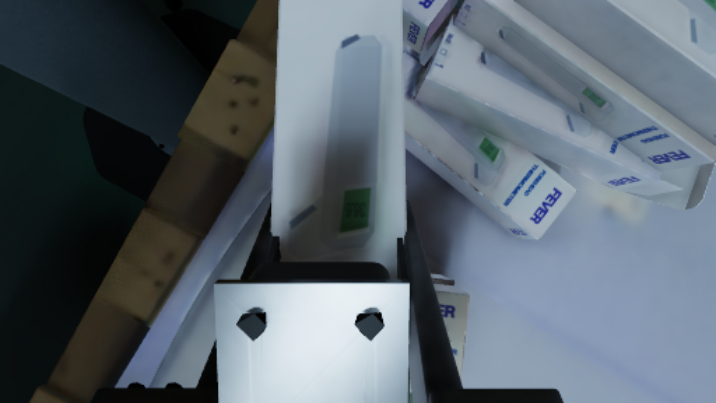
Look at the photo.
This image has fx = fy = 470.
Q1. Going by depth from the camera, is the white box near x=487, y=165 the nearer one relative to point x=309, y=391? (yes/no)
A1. no

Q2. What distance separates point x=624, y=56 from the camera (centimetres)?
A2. about 23 centimetres

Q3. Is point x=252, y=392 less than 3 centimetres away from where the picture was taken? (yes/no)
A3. no

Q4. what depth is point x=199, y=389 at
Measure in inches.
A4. about 4 inches

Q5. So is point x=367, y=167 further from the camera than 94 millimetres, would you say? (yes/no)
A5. yes

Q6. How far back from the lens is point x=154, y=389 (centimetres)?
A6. about 10 centimetres

